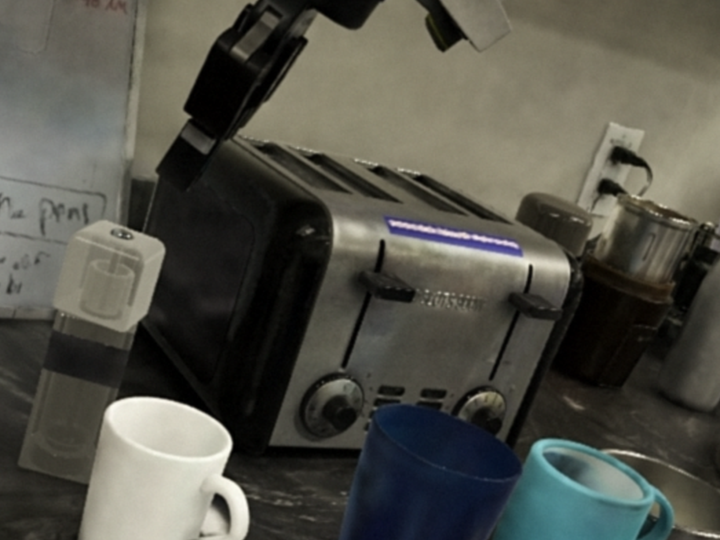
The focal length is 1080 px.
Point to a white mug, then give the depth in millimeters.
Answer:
(160,526), 553 millimeters

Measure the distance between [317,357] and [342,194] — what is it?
0.119 meters

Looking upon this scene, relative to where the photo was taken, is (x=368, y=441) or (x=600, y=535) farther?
(x=600, y=535)

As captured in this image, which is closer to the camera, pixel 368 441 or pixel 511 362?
pixel 368 441

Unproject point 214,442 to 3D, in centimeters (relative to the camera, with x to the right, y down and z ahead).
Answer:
(-8.2, 9.7, 59.5)

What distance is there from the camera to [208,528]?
25.50 inches

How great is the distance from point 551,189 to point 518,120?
0.417 ft

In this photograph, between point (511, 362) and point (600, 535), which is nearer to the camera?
point (600, 535)

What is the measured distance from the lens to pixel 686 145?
1.520 m

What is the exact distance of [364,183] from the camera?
2.854 feet

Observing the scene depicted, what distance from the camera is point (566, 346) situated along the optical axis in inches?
47.57

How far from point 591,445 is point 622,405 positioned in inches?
6.56

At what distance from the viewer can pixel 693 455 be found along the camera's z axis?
1093 millimetres

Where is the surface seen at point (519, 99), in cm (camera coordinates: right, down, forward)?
(18.1, -19.4, 128.7)

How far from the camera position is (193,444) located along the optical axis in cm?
60.5

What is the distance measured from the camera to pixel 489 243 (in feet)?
2.663

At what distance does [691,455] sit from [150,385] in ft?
1.866

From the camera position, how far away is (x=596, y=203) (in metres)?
1.446
